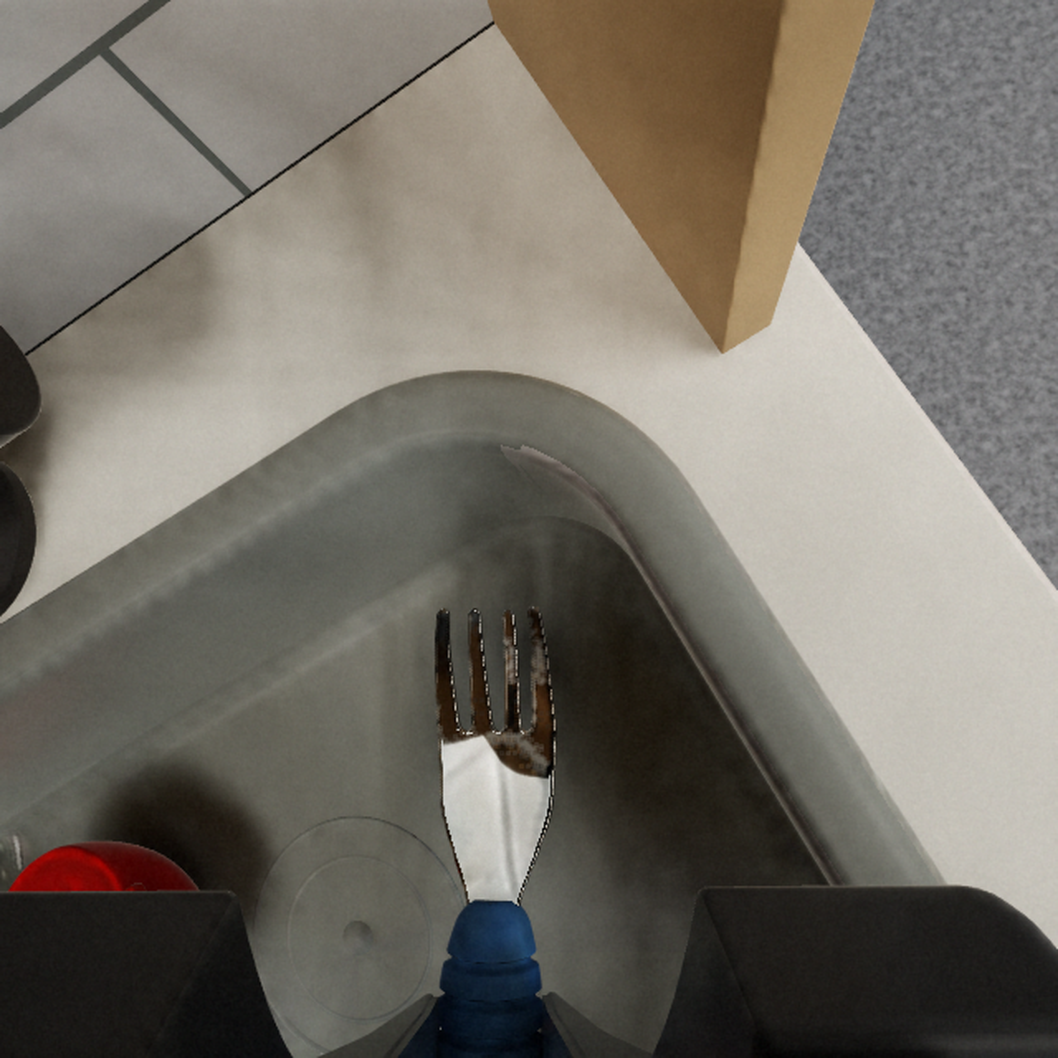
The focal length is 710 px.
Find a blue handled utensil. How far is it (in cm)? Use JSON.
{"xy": [501, 984], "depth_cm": 12.8}
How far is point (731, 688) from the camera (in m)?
0.102
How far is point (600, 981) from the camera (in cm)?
16.5
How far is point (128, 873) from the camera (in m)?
0.168
